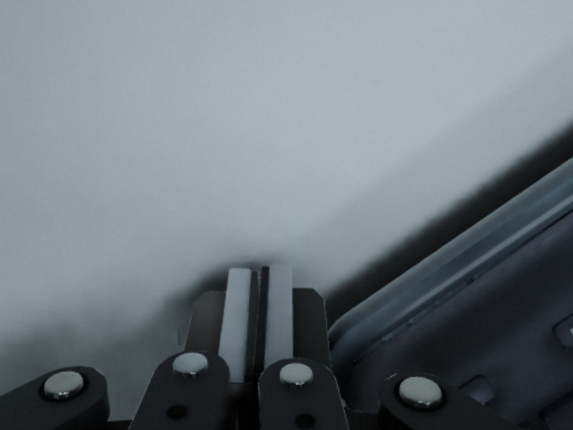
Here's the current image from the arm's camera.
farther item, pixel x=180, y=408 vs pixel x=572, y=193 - Pixel x=572, y=193
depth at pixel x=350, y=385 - 125 mm
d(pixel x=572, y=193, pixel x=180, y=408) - 87 mm
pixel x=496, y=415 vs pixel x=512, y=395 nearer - Pixel x=496, y=415
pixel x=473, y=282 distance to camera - 121 mm
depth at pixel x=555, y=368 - 126 mm
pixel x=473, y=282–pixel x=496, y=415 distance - 41 mm
